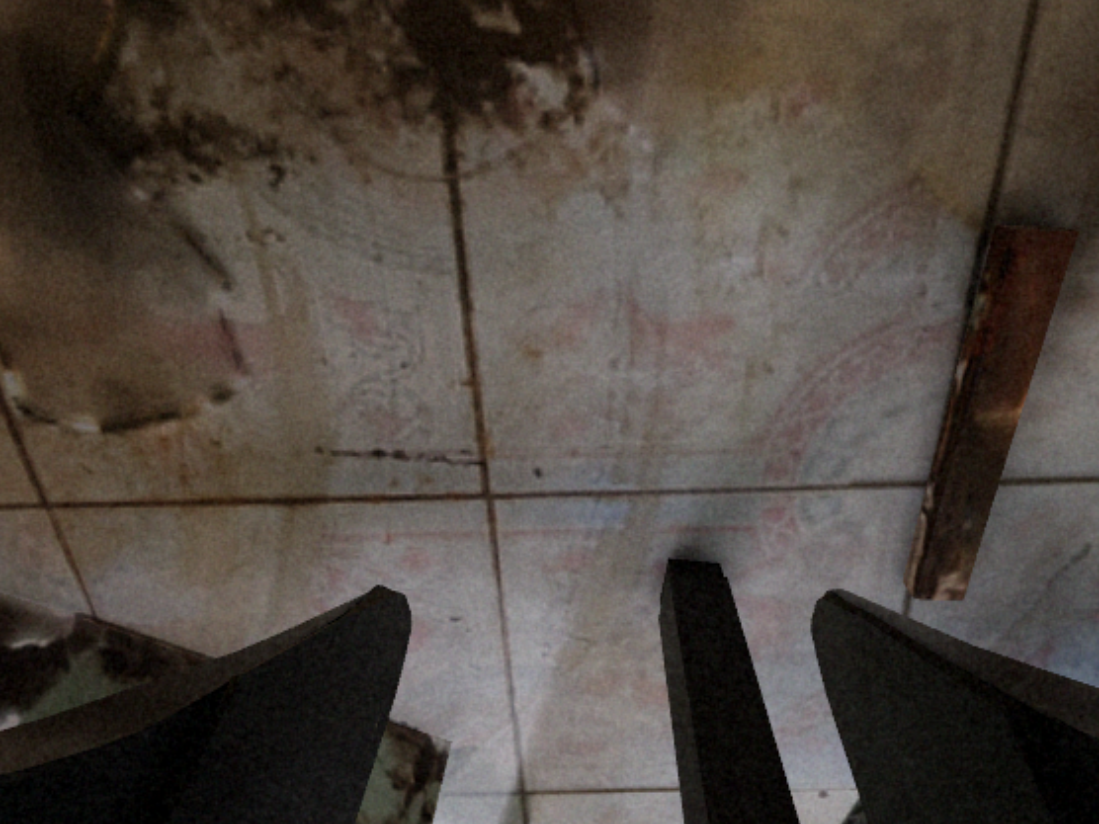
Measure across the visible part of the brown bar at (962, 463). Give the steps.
Physical size ≈ 25.1 cm
Edges: (920, 600), (1038, 225)
Apparent size = √((1038 − 920)² + (600 − 225)²) = 393 px
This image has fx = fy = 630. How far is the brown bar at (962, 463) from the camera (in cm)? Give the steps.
Distance from the camera = focal length × physical size ÷ apparent size = 630 × 25.1 ÷ 393 = 40.2 cm
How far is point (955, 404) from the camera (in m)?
0.393
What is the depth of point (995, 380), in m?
0.375
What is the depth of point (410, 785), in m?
0.472
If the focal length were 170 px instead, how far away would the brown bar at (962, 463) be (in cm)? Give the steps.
Distance from the camera = focal length × physical size ÷ apparent size = 170 × 25.1 ÷ 393 = 10.9 cm
